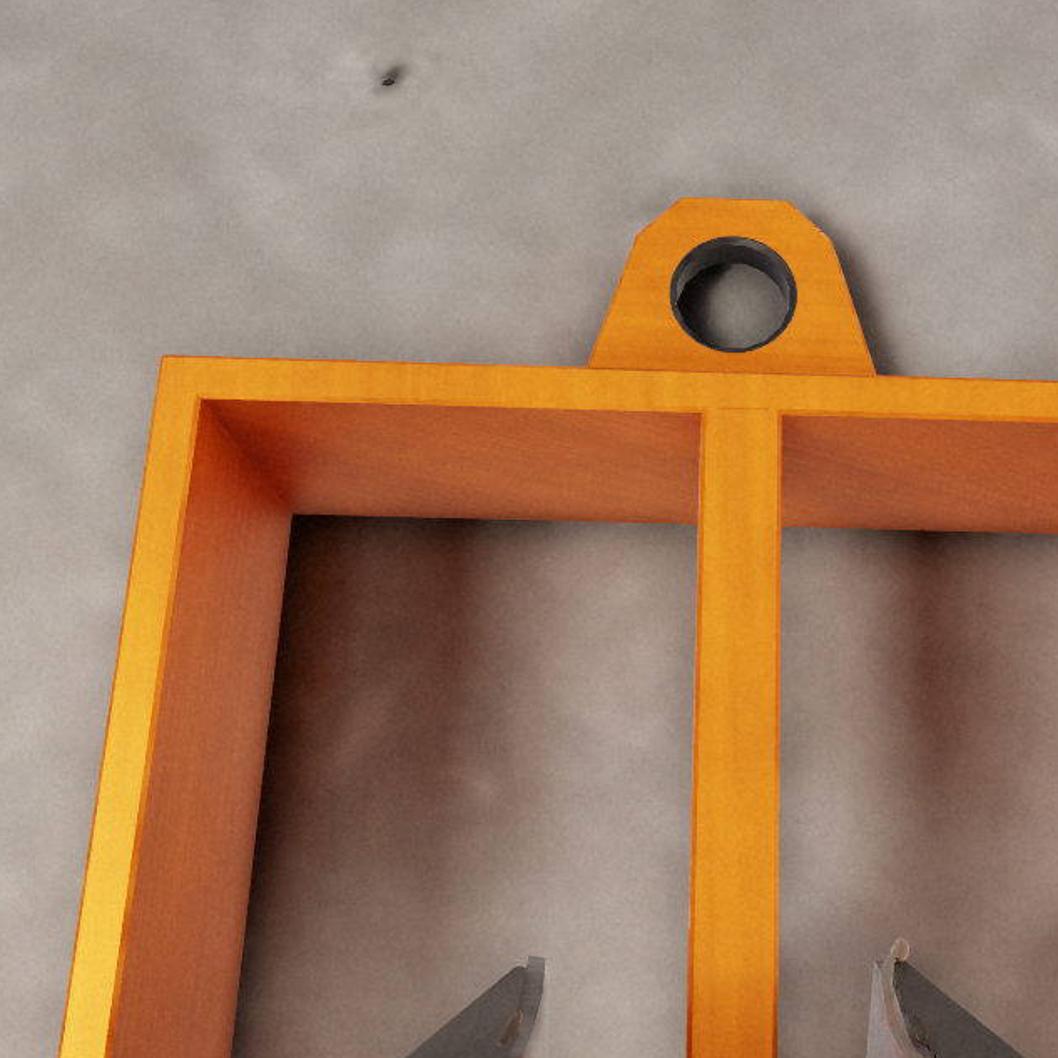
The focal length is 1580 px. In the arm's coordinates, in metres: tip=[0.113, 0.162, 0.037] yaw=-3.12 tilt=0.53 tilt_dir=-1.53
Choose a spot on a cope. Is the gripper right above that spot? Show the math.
Cope: pixel (214, 585)
Spot straight below the gripper: (704, 1022)
Offset right in the picture ≈ -0.045 m
Offset up in the picture ≈ 0.036 m
Picture right, in the arm's axes = (cos(yaw), sin(yaw)) = (cos(-3.12), sin(-3.12)) = (-1.000, -0.022)
Picture up, in the arm's axes = (-sin(yaw), cos(yaw)) = (0.022, -1.000)
Move = offset right × picture right + offset up × picture up = -0.045 × (-1.000, -0.022) + 0.036 × (0.022, -1.000) = (0.046, -0.035) m
Goal = tip + move = (0.113, 0.162) + (0.046, -0.035) = (0.159, 0.127) m
Distance to move = √(0.046² + (-0.035)²) = 0.058 m
Lined up (within 0.02 m)? 0.058 ≥ 0.02, so no
